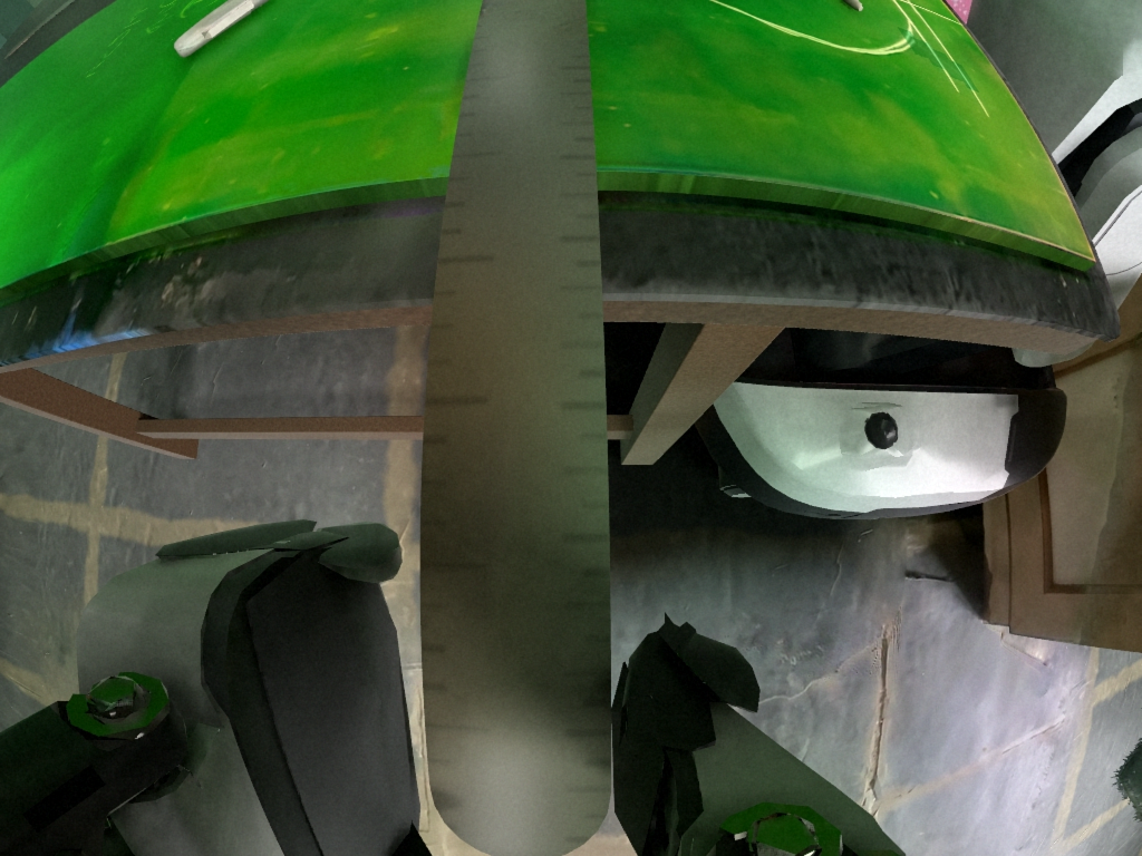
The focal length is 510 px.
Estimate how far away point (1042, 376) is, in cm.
66.1
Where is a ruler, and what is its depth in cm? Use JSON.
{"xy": [544, 369], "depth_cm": 7.8}
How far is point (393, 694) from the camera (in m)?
0.063
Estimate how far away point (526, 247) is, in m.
0.083
